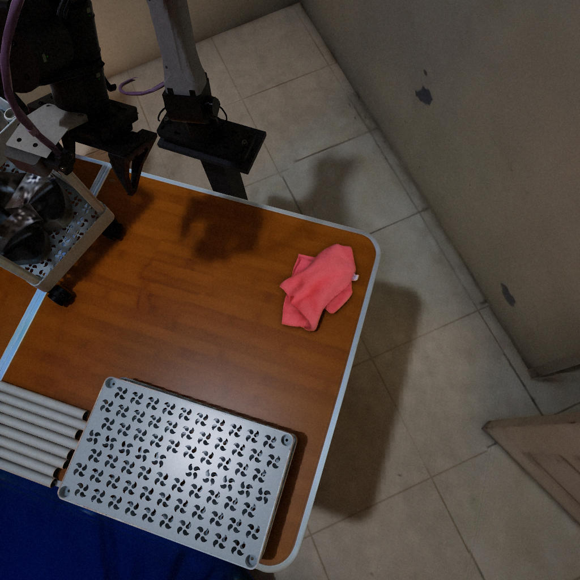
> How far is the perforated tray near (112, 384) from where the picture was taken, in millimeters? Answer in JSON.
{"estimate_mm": 744}
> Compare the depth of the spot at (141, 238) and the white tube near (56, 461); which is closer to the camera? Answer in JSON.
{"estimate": "white tube near (56, 461)"}
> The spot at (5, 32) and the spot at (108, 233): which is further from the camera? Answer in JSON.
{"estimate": "spot at (108, 233)"}
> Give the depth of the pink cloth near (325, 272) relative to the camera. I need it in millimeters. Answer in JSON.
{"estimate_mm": 808}
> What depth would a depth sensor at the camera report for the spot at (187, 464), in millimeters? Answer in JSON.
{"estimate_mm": 671}
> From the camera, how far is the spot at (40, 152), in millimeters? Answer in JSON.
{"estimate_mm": 451}
